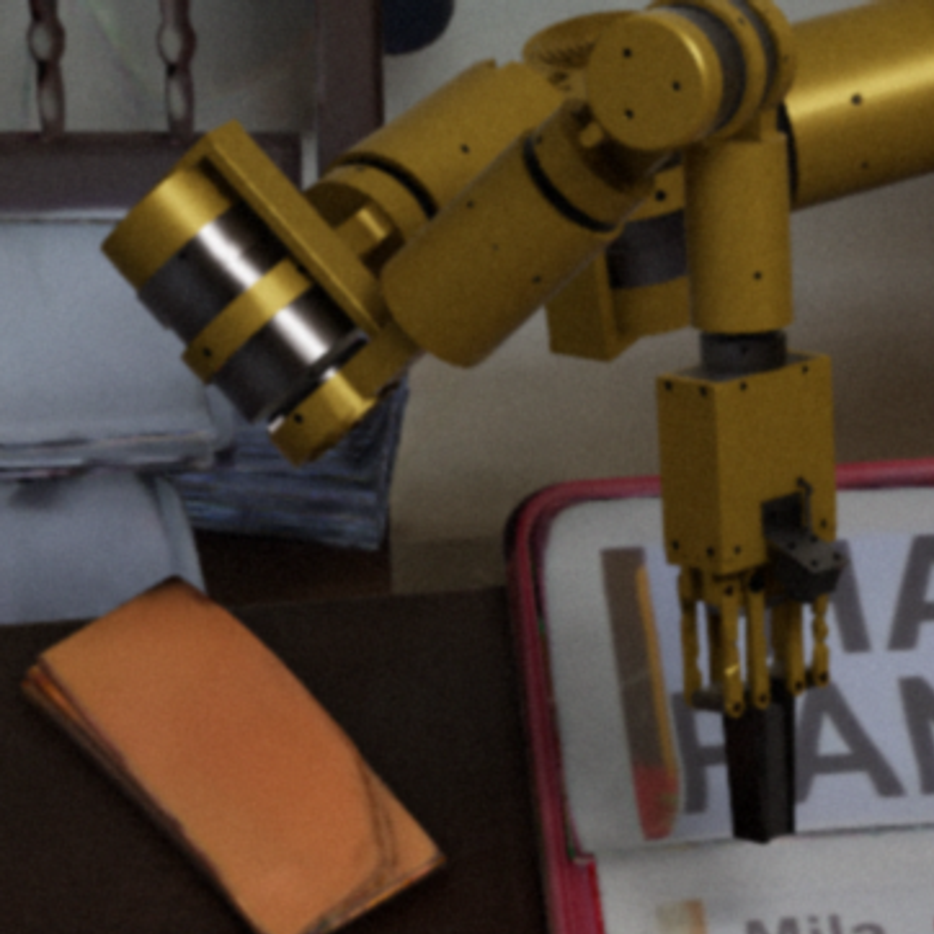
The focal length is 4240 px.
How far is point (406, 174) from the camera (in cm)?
213.7
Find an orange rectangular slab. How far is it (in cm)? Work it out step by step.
Location: (192, 734)
Edges: (163, 835), (311, 694)
Span in the image = √((311 − 163)² + (835 − 694)²) = 204 px
True span ≈ 11.1 cm
Depth = focal length × true span ÷ span in the image = 4240 × 11.1 ÷ 204 = 230.7 cm
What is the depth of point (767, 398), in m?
2.04
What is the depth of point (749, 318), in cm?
201.6
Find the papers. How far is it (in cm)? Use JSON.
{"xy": [166, 447], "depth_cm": 267.5}
